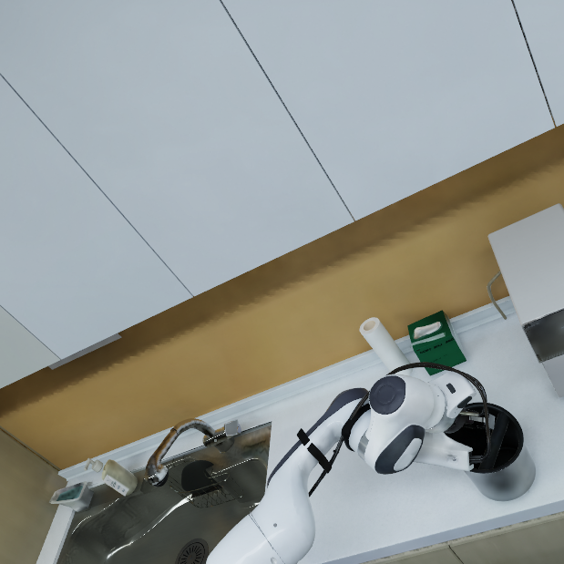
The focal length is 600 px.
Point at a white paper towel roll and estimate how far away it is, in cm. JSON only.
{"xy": [376, 341], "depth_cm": 167.7}
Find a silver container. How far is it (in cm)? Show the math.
Location: (510, 484)
Edge pixels: (479, 490), (534, 463)
Size in the image = √((534 - 479)² + (490 - 463)²) = 61 px
True size ≈ 13.9 cm
Depth = focal length · true size / size in the image = 600 · 13.9 / 61 = 136.7 cm
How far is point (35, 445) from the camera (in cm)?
222.0
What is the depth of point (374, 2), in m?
0.962
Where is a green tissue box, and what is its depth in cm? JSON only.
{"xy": [446, 343], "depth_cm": 165.0}
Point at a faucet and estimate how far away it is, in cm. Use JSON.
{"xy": [157, 481], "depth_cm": 168.9}
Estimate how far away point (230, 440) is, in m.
1.983
